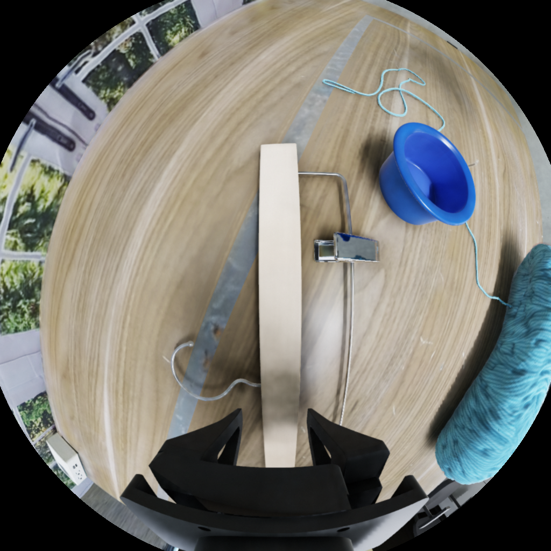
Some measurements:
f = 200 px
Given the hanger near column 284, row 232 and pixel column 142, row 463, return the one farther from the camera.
Pixel column 142, row 463.
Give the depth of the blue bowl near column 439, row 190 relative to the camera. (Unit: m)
0.131 metres.
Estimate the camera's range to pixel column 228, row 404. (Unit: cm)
14.5 centimetres.
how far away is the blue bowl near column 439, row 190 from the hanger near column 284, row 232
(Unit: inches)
5.9 inches.
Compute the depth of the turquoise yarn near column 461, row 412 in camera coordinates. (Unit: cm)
11.4 centimetres.
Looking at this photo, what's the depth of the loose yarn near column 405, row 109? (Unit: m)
0.137 metres.
